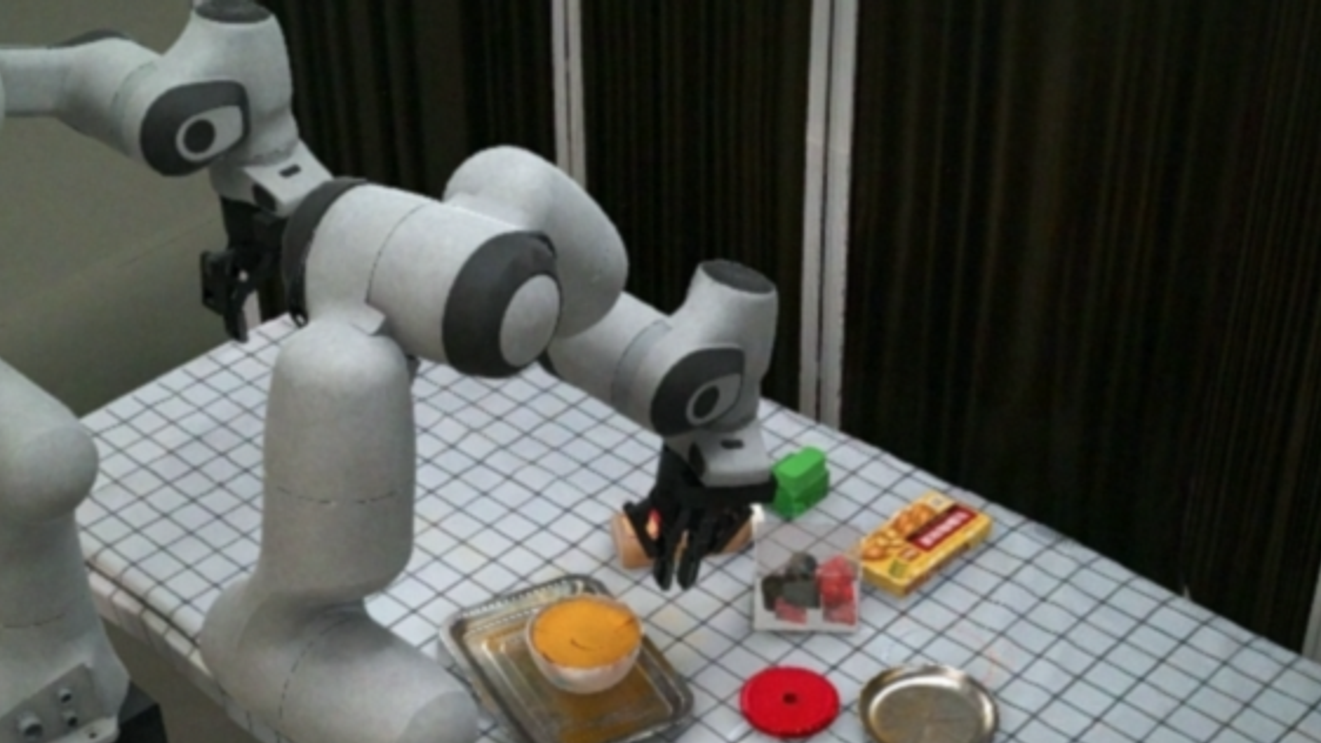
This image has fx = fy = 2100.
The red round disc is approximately 0.10 meters in width.
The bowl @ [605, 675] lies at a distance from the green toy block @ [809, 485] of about 0.39 meters.
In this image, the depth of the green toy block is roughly 2.31 meters.
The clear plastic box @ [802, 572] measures 0.11 meters across.
